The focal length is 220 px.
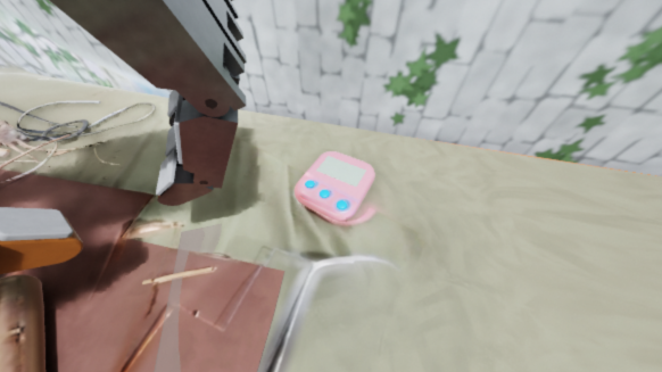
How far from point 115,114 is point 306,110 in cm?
28.5

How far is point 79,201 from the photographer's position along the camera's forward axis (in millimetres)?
210

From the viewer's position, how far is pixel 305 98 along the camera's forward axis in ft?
1.03

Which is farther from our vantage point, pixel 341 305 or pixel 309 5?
pixel 309 5

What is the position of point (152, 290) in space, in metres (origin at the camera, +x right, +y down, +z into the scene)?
(-0.140, 0.082, 0.162)

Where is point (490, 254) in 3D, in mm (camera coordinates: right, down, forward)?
(137, 59, 194)

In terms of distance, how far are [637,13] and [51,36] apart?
74.6 centimetres

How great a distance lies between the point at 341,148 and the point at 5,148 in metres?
0.45

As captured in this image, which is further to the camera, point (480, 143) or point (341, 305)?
point (480, 143)

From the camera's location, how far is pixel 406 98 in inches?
11.04

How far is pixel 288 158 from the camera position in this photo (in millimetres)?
253

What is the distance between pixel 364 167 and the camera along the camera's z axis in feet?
0.75

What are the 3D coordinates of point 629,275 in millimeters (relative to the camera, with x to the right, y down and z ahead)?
(238, 72, 186)

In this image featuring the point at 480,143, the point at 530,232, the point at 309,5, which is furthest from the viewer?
the point at 480,143

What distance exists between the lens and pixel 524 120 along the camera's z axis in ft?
0.88

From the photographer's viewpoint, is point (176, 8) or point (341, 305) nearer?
point (176, 8)

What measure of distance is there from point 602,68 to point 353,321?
0.32m

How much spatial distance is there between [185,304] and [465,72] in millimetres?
344

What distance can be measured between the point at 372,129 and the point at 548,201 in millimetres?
211

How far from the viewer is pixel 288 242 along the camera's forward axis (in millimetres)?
186

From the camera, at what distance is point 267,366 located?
0.14 metres

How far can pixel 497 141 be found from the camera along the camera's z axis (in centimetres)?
29.5

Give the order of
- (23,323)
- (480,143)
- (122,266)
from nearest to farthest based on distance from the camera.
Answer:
(23,323)
(122,266)
(480,143)
